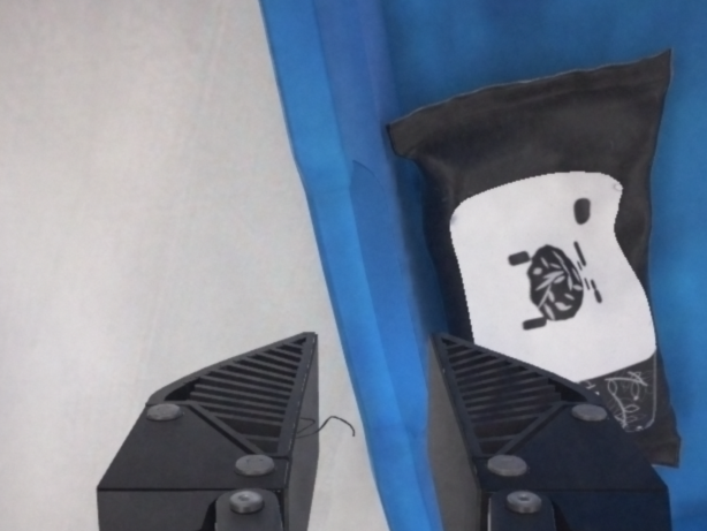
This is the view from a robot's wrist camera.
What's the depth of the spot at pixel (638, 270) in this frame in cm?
about 26.3 cm

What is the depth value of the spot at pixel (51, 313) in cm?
about 30.0 cm

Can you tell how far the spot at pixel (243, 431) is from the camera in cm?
about 13.3 cm

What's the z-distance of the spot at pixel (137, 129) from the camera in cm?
about 27.8 cm

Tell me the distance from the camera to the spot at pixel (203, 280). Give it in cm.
about 29.6 cm

